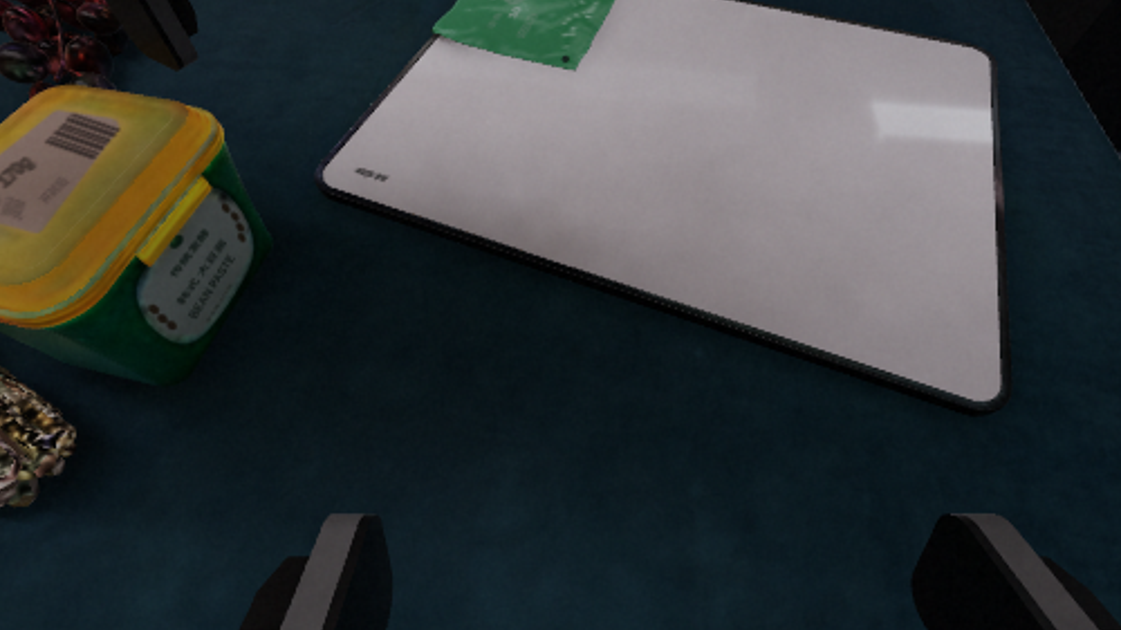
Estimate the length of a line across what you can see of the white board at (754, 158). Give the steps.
Real size ≈ 29.6 cm
Endpoints: (421, 47), (1006, 242)
Apparent size = √((1006 − 421)² + (242 − 47)²) = 617 px
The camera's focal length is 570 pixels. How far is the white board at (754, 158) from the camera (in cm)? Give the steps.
Distance = focal length × real size ÷ apparent size = 570 × 29.6 ÷ 617 = 27.3 cm
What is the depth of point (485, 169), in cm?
26.6
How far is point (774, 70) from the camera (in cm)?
30.4
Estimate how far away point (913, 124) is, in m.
0.279
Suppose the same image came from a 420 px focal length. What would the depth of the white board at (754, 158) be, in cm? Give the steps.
Distance = focal length × real size ÷ apparent size = 420 × 29.6 ÷ 617 = 20.1 cm
